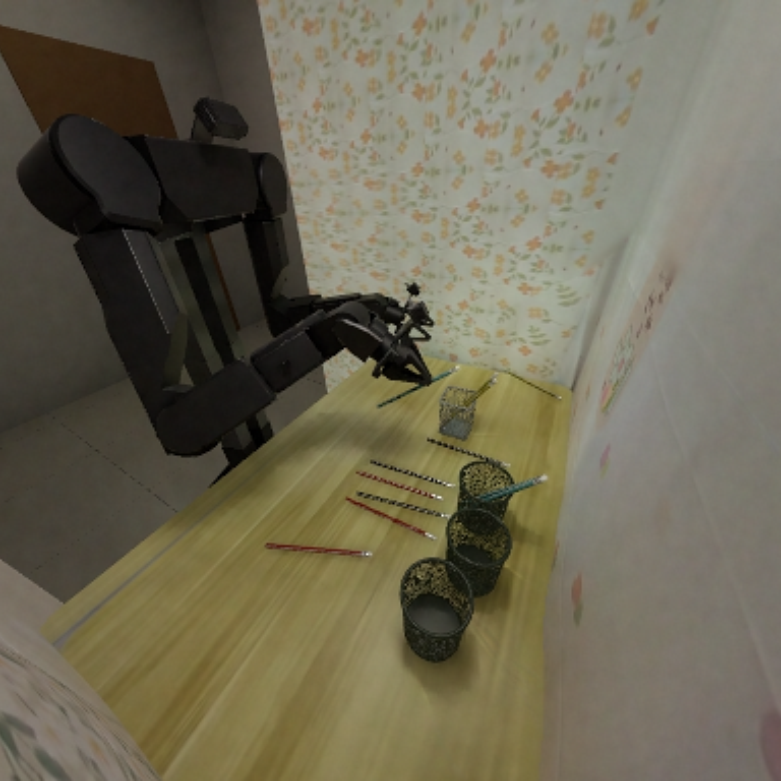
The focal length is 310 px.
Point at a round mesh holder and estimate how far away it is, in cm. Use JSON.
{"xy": [428, 627], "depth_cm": 41.9}
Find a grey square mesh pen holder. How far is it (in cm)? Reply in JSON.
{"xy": [462, 436], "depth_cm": 71.1}
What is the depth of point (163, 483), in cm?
161.3
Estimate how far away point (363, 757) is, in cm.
32.8
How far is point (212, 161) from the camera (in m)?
0.570
